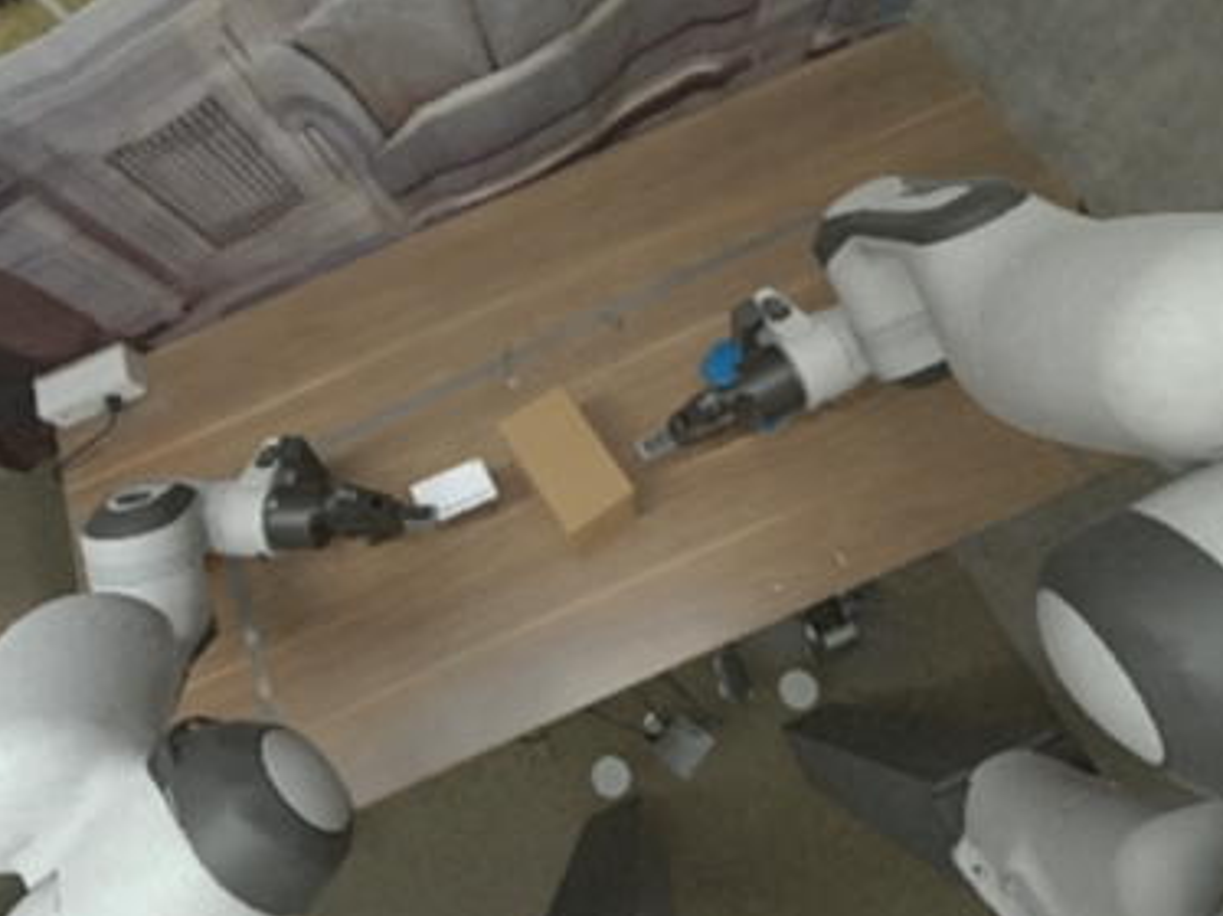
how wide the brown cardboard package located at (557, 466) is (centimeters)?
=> 9.2 centimetres
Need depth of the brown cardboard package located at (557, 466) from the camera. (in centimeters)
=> 71.0 centimetres
